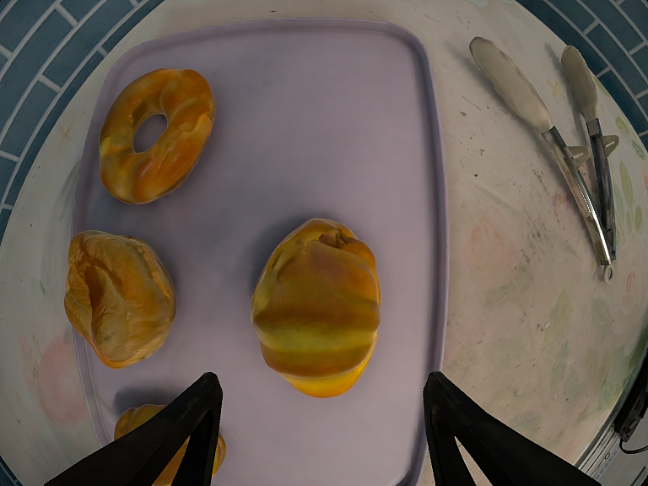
- Camera-to-pixel [406, 222] range?
- ~6.5 in
- Tell me how far into the scene pixel [72, 432] sits, measured from the camera.
- ~6.1 in
- If you measured straight from pixel [108, 176] to pixel [597, 229] with a ruler, what would you get?
- ~15.1 in
- Tell me the distance from the camera to pixel [175, 386].
- ~6.2 in
